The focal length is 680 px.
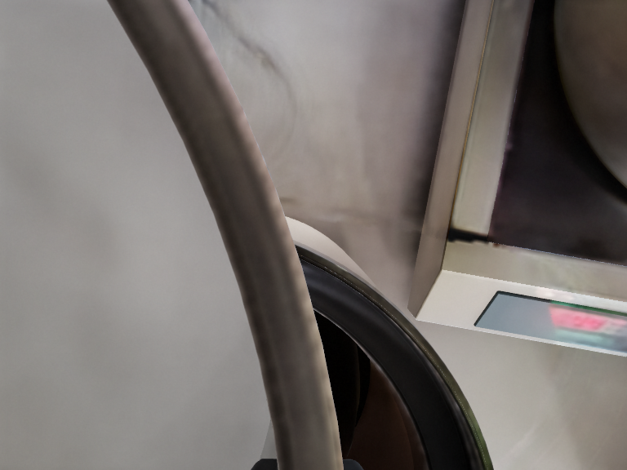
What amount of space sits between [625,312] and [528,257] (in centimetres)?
7.9

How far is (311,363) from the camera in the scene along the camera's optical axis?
74mm

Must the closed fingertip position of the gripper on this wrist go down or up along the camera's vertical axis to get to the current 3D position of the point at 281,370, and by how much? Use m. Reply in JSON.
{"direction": "up", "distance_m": 0.027}

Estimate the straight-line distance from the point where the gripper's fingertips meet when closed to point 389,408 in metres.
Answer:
0.254

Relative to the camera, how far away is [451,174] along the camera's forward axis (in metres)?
0.468

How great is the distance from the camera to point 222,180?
0.072 metres

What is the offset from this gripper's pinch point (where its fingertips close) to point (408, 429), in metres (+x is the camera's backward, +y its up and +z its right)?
(-0.161, -0.036, 0.039)

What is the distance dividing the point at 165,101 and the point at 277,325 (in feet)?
0.088

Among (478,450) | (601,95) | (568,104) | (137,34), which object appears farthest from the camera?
(568,104)

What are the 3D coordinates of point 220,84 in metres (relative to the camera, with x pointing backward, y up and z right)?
(-0.071, 0.016, -0.010)

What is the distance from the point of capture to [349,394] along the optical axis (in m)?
0.409

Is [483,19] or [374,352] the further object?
[483,19]

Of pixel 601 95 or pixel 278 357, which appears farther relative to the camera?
pixel 601 95

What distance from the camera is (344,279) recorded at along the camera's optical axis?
224 mm

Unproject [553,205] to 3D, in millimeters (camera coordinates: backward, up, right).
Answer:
(-449, 20, 158)

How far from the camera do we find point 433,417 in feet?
0.823

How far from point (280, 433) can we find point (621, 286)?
0.431 meters

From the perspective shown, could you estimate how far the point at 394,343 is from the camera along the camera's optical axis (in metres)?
0.248

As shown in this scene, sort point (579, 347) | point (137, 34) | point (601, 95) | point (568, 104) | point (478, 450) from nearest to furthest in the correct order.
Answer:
point (137, 34)
point (478, 450)
point (601, 95)
point (568, 104)
point (579, 347)

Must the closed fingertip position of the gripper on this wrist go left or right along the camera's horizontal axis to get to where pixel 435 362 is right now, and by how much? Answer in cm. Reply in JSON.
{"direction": "right", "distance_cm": 4.1}

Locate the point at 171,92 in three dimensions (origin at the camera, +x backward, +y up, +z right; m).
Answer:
(-0.072, 0.015, -0.015)

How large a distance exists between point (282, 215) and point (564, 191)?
412mm

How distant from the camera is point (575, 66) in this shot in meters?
0.406

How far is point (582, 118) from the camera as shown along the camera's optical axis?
0.425 m

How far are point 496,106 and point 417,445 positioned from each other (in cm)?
25.7

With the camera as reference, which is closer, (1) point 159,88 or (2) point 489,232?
(1) point 159,88
